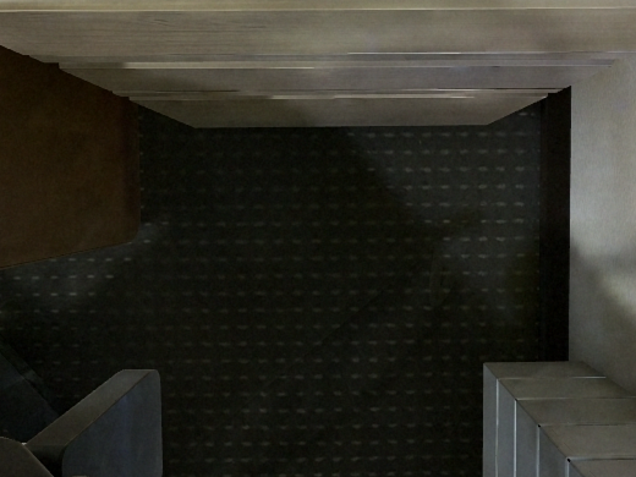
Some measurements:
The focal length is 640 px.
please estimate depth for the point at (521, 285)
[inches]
36
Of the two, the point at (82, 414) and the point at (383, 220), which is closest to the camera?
point at (82, 414)
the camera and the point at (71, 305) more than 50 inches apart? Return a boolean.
false
